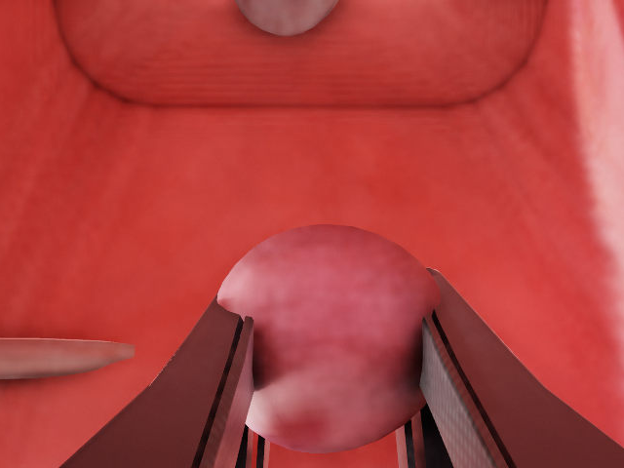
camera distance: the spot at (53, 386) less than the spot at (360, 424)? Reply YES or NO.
NO
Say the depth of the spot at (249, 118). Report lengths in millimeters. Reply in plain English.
The distance from the camera to the spot at (249, 118) is 224 millimetres.
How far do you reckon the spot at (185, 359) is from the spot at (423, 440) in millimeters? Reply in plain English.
From the spot at (185, 359) to the spot at (423, 440) it is 38 millimetres.
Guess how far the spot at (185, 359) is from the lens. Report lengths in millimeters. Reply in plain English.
The camera sees the spot at (185, 359) at a depth of 76 millimetres.
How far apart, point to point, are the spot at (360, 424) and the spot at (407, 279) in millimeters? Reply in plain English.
Straight-line distance, the spot at (360, 424) to the spot at (407, 279): 19 millimetres.
